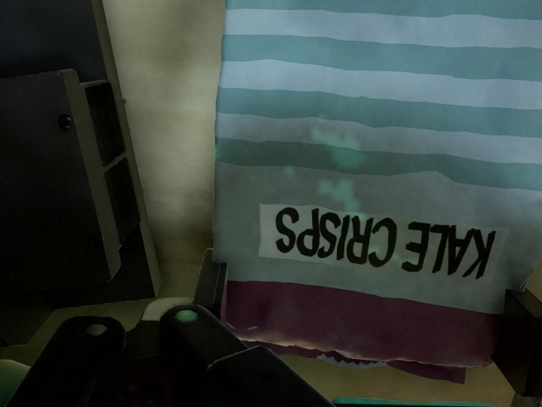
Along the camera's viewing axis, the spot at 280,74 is 0.12 metres out.
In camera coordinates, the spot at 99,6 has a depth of 0.15 metres.
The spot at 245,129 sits 0.13 metres from the camera.
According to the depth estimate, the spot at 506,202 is 0.13 metres from the camera.
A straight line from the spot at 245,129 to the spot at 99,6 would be 0.06 metres long.
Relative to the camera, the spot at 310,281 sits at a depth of 0.14 metres.
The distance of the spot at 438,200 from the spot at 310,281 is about 0.04 metres.
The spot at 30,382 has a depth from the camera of 0.09 metres.
